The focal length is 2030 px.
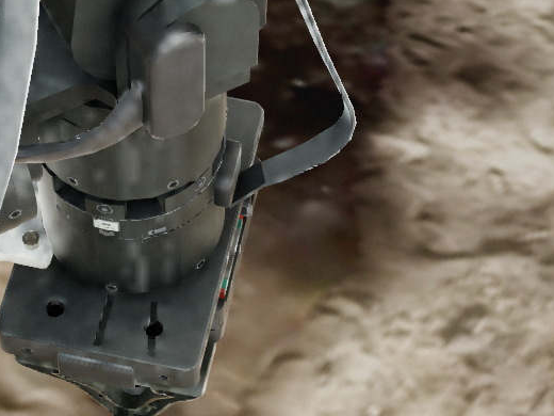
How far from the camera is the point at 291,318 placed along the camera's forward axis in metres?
0.751

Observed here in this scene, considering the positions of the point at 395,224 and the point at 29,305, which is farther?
the point at 395,224

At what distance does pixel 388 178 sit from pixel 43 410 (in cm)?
16.4

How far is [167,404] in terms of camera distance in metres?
0.690

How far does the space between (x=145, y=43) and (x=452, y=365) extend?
0.299m

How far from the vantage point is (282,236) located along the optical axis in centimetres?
77.0

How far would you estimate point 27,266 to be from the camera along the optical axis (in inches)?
24.99

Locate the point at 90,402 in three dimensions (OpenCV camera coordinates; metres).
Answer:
(-0.066, 0.069, 0.726)

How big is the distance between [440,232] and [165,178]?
22.2cm

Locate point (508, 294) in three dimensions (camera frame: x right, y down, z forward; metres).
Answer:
(0.087, 0.033, 0.763)

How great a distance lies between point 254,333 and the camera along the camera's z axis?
2.443ft

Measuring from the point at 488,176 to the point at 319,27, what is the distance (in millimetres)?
96

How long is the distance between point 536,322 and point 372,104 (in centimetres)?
11.5

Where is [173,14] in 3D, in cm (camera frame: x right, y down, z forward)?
(-2.4, -4.5, 47.8)

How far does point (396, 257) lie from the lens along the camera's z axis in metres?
0.770

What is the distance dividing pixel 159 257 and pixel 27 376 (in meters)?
0.139

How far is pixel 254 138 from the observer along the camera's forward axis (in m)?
0.661

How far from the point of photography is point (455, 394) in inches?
29.16

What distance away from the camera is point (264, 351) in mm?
741
